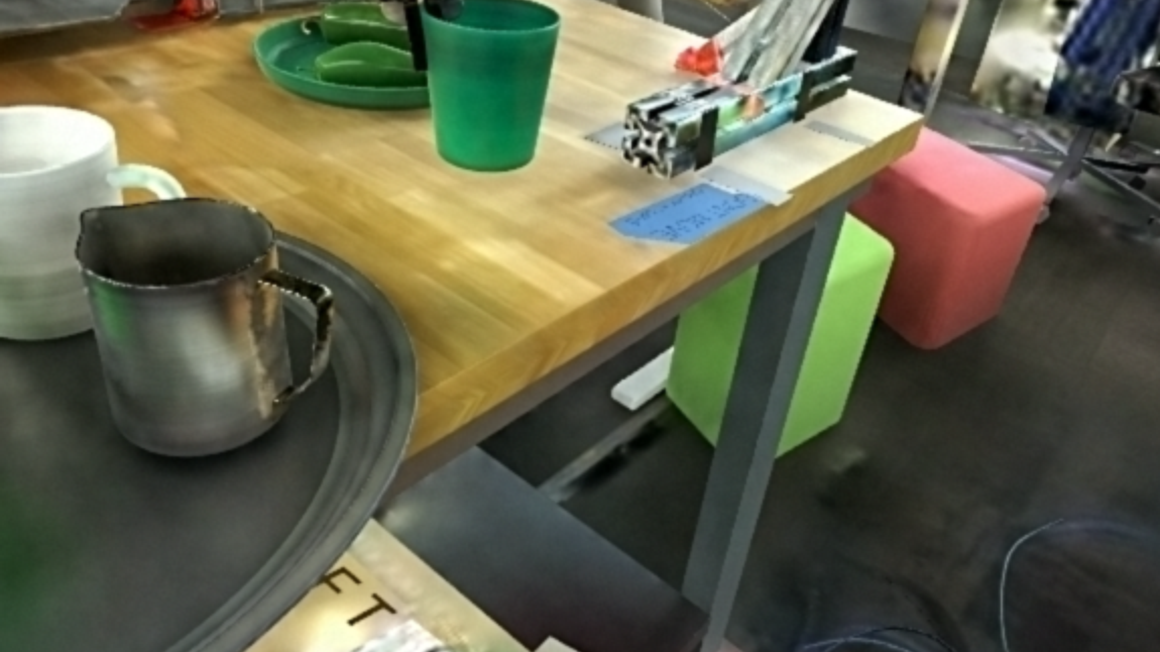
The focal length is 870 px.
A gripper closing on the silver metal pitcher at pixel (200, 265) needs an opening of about 0.085 m.
